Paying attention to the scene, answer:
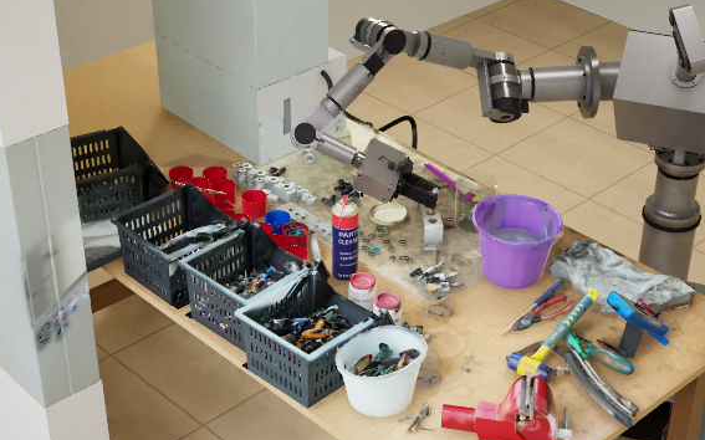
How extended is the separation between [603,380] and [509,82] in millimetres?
830

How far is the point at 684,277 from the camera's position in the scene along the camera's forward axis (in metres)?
3.385

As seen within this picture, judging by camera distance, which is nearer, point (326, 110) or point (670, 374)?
point (670, 374)

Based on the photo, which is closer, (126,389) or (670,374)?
(670,374)

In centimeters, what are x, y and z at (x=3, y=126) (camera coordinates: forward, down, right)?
(233.2, -16.3, -60.8)

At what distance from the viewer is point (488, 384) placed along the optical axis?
2432mm

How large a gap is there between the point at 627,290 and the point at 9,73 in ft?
4.088

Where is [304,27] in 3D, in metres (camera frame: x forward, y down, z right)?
(2.992, -0.430, -0.108)

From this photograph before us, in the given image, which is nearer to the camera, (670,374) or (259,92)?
(670,374)

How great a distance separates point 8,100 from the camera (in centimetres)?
231.7

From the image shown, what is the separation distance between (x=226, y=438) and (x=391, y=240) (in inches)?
43.33

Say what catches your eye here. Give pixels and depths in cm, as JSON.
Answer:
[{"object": "black parts basket", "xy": [207, 213], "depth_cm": 281.4}, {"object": "red vice", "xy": [543, 420], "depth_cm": 224.7}, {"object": "jar lid", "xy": [382, 209], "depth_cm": 292.2}, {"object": "red pliers", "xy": [524, 325], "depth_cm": 256.7}]

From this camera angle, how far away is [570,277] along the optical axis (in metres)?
2.676

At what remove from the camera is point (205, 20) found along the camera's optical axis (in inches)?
119.28

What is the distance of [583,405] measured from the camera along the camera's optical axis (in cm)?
238.4

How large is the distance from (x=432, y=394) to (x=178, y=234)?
0.693m

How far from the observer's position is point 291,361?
2.345 m

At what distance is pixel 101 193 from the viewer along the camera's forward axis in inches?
111.37
